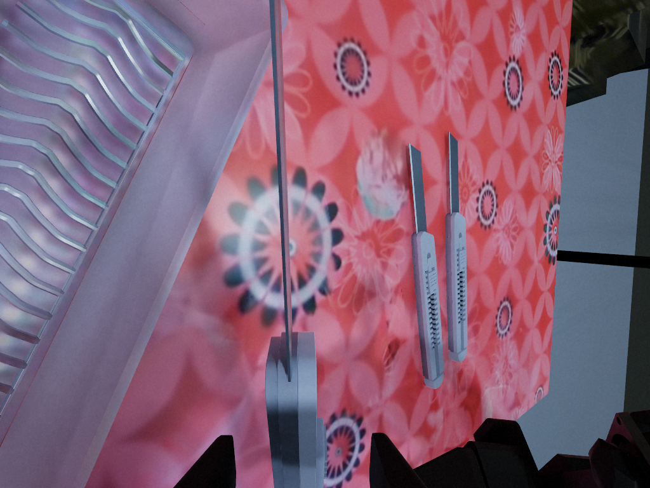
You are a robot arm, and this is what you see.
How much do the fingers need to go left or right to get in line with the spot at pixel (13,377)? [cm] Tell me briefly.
11.6 cm left, more or less.
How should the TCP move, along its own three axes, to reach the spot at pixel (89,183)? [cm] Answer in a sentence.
It's 9.4 cm left, 3.8 cm up and 11.0 cm forward.
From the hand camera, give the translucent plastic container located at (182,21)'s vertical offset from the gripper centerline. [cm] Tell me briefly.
Roughly 10.6 cm up.
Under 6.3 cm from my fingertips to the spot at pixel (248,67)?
No
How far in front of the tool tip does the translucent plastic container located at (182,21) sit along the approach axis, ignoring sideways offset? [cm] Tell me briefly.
Still 15.8 cm.
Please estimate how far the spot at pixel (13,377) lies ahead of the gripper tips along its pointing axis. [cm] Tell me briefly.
Something like 6.8 cm.
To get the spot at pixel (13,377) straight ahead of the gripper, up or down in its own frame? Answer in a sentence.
The gripper should go down.
